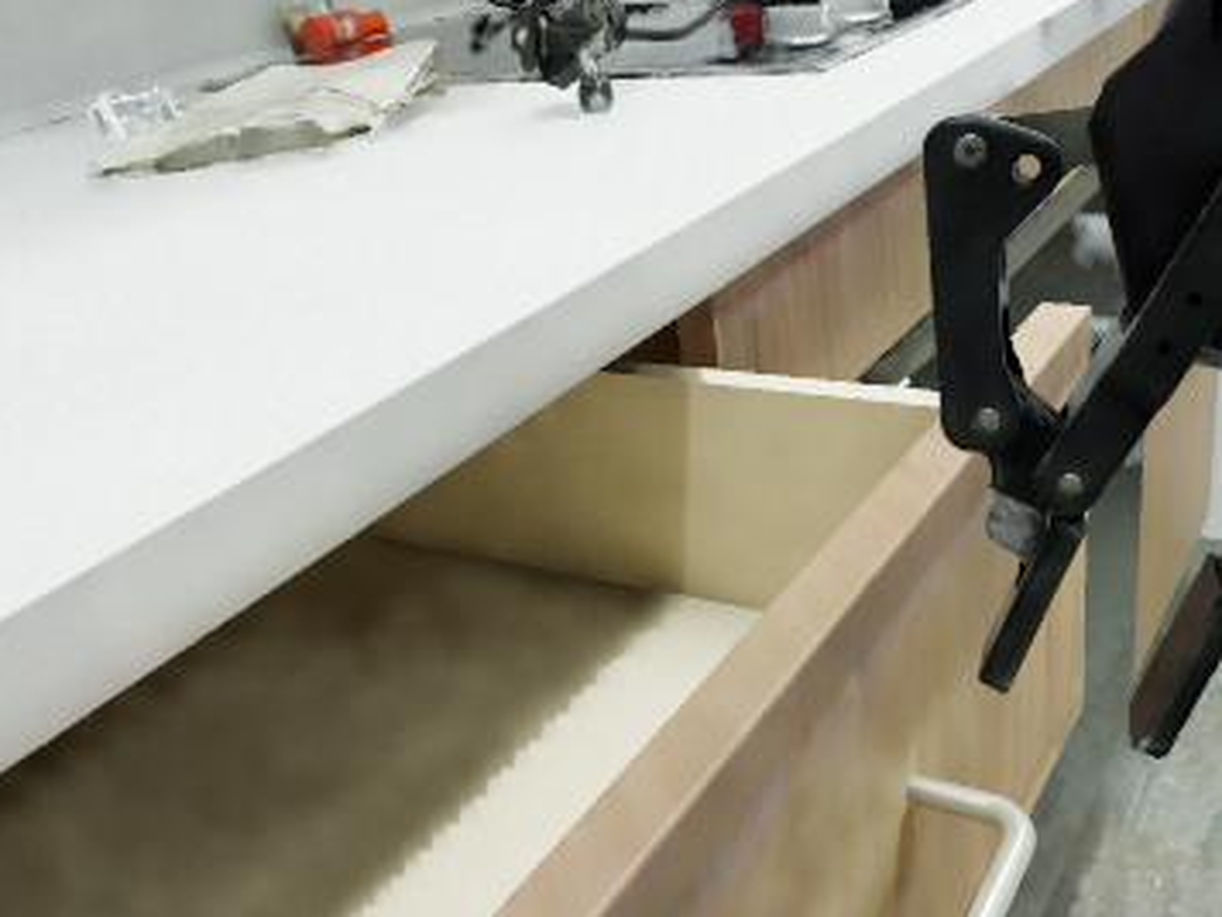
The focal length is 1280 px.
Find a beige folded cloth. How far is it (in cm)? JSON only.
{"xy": [252, 135], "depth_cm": 71.4}
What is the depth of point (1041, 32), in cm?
76.8
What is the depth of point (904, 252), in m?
0.69
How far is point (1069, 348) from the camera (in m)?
0.42
